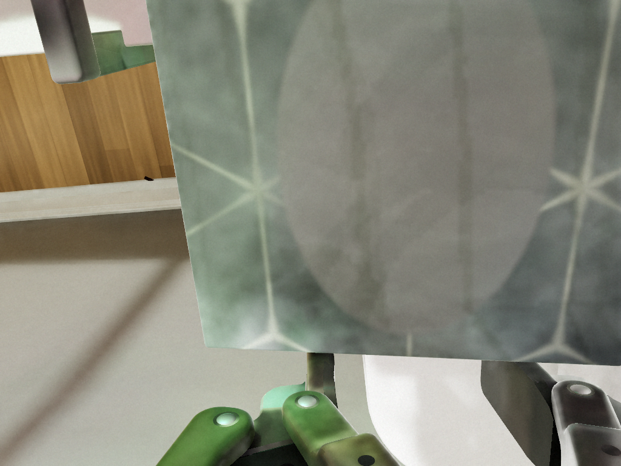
how much farther the spot at (151, 91) is than the spot at (188, 292): 35.2 centimetres.
how much farther the spot at (23, 62) is than the spot at (521, 434): 89.2 centimetres.
how much farther the spot at (0, 235) is than the spot at (199, 141): 86.1 centimetres.
the spot at (53, 196) observed depth: 112.6 centimetres.
3D dist the spot at (521, 434) to the spot at (199, 141): 11.3 centimetres.
distance between the spot at (53, 196) and the spot at (188, 292): 63.9 centimetres.
